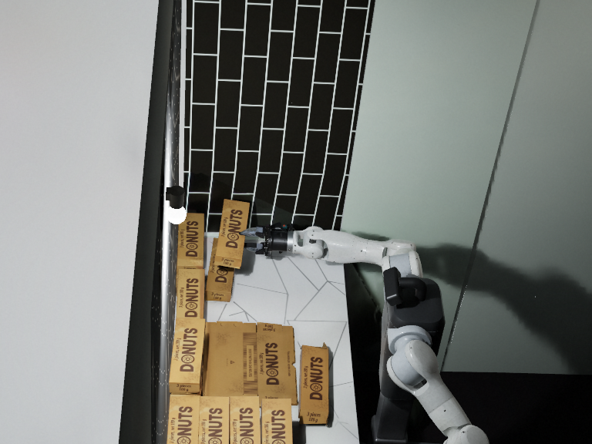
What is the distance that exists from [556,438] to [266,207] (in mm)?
1602

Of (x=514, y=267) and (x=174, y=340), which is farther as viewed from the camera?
(x=514, y=267)

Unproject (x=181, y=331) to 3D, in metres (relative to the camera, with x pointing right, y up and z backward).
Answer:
(-0.376, -0.360, -3.732)

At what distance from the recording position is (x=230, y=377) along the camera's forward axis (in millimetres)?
3858

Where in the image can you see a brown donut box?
[317, 381]

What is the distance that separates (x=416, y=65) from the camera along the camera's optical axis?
12.645 ft

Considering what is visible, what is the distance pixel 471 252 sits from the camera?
4.499 meters

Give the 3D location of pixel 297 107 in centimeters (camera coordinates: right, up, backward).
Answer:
(0.4, 40.0, -397.9)

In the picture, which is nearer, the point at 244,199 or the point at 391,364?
the point at 391,364

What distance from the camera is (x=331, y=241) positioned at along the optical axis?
3.970 metres

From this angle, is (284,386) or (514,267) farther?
(514,267)

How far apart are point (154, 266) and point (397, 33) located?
185.9 centimetres

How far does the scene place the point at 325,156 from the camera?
4138mm

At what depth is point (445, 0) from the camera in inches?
145.08

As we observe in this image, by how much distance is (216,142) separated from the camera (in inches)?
160.42

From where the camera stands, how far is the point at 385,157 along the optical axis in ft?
13.536

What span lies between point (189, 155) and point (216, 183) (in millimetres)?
165

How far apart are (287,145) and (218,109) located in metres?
0.295
